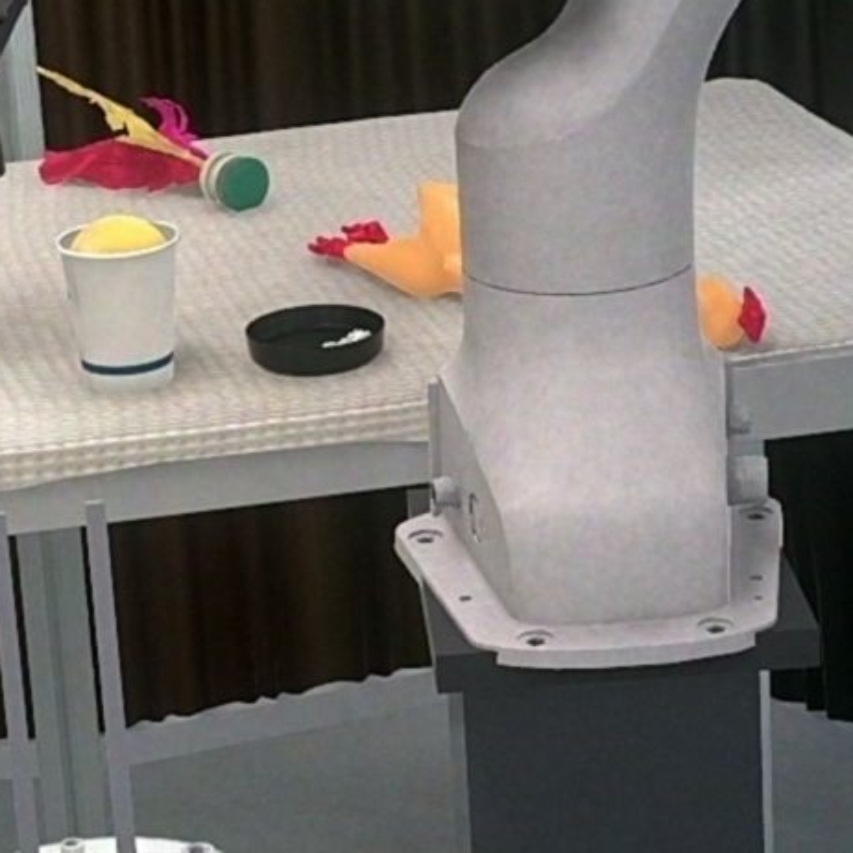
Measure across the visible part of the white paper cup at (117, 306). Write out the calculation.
True size ≈ 5.9 cm
Endpoints: (72, 310), (175, 303)
Apparent size = √((175 - 72)² + (310 - 303)²) = 103 px
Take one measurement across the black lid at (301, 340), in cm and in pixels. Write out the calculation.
True size ≈ 7.9 cm
Endpoints: (247, 340), (383, 340)
Apparent size = 383 - 247 = 136 px
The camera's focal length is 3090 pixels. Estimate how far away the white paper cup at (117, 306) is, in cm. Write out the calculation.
Distance = focal length × true size / apparent size = 3090 × 5.9 / 103 = 177.0 cm
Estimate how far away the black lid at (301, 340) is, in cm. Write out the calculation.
Distance = focal length × true size / apparent size = 3090 × 7.9 / 136 = 179.5 cm
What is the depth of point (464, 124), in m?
1.428
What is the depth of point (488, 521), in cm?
141.0
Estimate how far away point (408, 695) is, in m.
2.718
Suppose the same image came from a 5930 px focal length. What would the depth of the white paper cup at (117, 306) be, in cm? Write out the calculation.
Distance = focal length × true size / apparent size = 5930 × 5.9 / 103 = 339.7 cm
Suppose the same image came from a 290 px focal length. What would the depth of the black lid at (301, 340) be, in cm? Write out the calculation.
Distance = focal length × true size / apparent size = 290 × 7.9 / 136 = 16.8 cm
